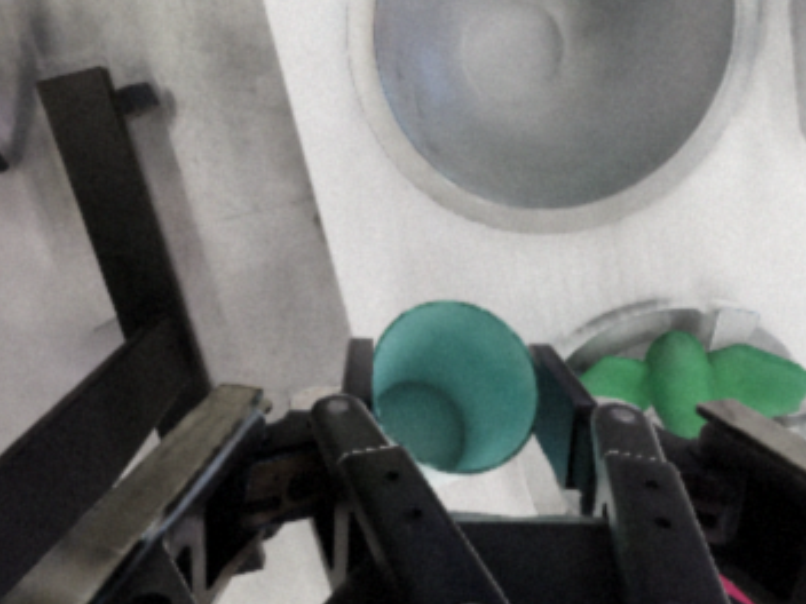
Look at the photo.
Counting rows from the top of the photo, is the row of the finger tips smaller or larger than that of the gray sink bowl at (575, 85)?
larger
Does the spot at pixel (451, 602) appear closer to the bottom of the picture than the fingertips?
yes
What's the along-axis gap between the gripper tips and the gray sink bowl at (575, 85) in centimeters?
about 13.7 cm
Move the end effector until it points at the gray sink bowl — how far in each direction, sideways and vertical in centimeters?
right 8.2 cm, up 8.7 cm
